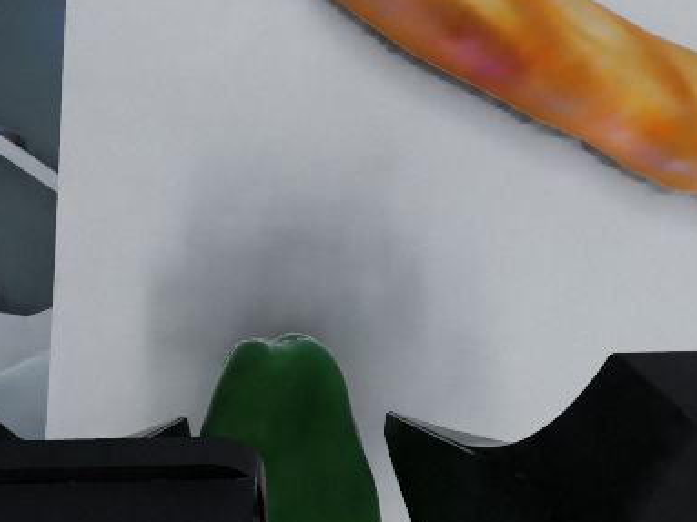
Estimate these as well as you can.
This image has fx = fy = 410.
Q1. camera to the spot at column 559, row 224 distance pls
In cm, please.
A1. Its depth is about 23.0 cm.

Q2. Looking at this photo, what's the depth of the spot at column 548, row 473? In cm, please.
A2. Depth: 7.0 cm.

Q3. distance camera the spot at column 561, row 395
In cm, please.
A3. 22.8 cm.

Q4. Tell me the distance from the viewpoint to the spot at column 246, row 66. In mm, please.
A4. Looks like 188 mm.

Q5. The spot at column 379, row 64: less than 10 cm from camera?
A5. no

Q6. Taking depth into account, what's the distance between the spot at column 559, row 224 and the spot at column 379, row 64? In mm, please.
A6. About 123 mm apart.

